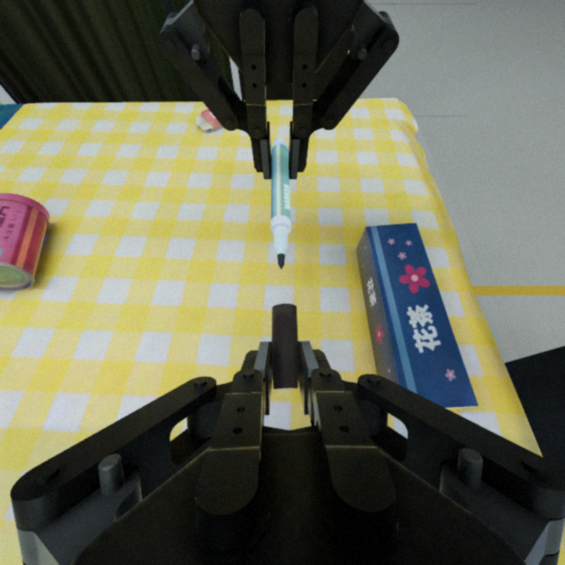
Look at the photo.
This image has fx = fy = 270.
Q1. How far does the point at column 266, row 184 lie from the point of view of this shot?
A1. Estimated at 34.2 cm.

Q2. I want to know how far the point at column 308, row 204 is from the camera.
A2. It's about 32.5 cm away.

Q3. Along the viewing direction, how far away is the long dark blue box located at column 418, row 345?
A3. 20.4 cm from the camera.

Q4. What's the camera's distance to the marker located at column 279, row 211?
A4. Somewhere near 19.5 cm.

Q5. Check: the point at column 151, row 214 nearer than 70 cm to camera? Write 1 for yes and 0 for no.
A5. 1

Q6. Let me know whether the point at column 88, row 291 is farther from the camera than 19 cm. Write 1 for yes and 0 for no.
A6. 1

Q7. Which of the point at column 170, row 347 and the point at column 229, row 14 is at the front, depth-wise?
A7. The point at column 229, row 14 is the nearer one.

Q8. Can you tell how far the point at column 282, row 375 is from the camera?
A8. About 13.8 cm.

